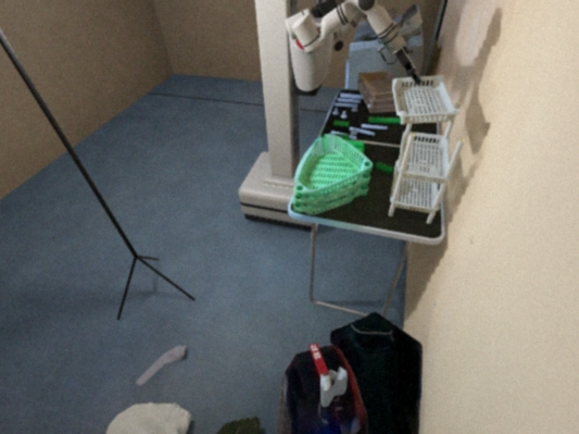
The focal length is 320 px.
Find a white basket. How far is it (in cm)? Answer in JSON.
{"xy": [395, 88], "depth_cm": 114.7}
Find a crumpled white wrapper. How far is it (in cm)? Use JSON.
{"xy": [327, 389], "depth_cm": 98.8}
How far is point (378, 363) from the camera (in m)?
1.183
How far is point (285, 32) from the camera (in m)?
1.459
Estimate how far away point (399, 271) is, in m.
1.417
